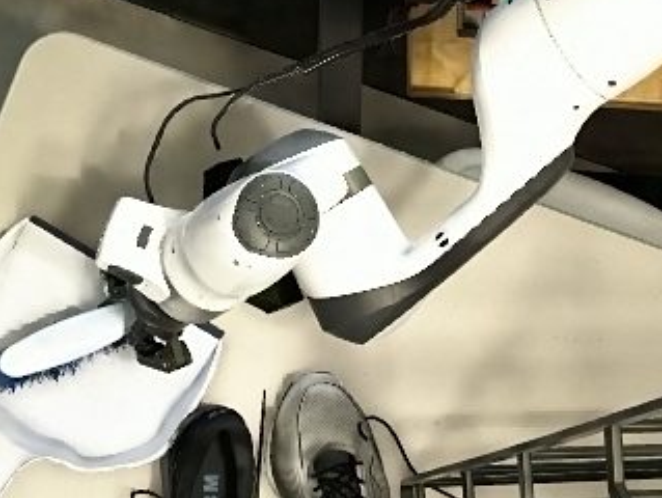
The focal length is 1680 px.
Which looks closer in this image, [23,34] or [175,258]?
[175,258]

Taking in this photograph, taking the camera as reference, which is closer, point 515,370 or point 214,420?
point 214,420

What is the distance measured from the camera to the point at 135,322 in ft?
5.01

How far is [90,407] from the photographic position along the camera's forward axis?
162.7 cm

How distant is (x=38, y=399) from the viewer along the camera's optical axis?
162.1cm

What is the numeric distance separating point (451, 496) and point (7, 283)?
48.5 cm

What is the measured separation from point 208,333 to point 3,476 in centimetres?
24.6

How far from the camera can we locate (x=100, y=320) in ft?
5.14

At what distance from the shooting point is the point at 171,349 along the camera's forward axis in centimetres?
151.6

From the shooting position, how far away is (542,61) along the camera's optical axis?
1265 mm

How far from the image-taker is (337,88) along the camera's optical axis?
2544 mm

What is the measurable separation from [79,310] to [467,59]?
555 millimetres

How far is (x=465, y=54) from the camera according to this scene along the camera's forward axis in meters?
1.91

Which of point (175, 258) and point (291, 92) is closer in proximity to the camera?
point (175, 258)

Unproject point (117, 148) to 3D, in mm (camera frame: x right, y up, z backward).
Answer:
(-215, 101, -1683)

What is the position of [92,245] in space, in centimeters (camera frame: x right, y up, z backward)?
(-23.7, 0.3, -166.0)

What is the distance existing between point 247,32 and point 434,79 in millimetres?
780
